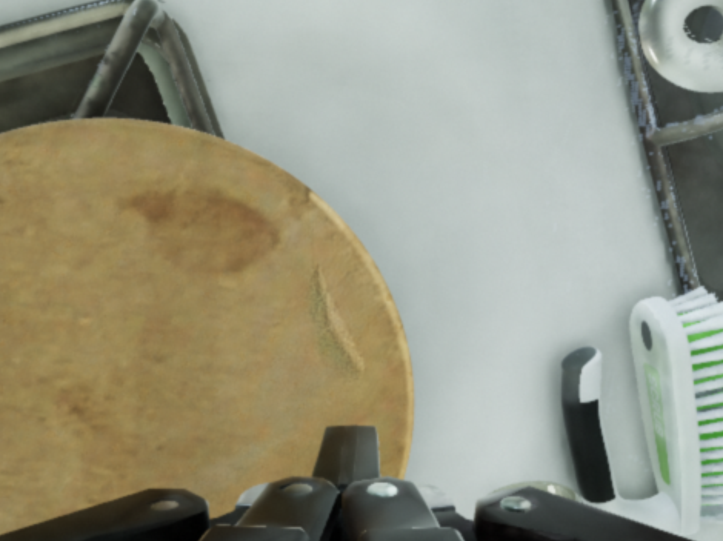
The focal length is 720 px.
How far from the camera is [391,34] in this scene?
0.279 metres

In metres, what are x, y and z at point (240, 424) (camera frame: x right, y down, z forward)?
(-0.037, 0.048, 0.221)

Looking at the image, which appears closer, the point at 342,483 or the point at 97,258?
the point at 342,483

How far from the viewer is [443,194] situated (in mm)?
289

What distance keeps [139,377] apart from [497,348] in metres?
0.150

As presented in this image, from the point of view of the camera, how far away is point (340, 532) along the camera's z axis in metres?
0.104

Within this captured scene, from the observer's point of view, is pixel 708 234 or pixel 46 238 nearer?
pixel 46 238

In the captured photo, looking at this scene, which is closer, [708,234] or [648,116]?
[648,116]

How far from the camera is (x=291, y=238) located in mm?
222

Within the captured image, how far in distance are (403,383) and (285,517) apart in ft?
0.468

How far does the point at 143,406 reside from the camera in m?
0.213

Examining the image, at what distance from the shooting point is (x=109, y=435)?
0.692 ft

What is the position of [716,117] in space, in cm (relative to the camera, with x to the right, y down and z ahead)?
(13.8, -5.9, 28.0)

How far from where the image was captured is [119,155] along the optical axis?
0.680 ft

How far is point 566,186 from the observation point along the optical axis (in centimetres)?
30.4

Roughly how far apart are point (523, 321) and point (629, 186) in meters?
0.076

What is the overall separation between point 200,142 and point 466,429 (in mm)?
162
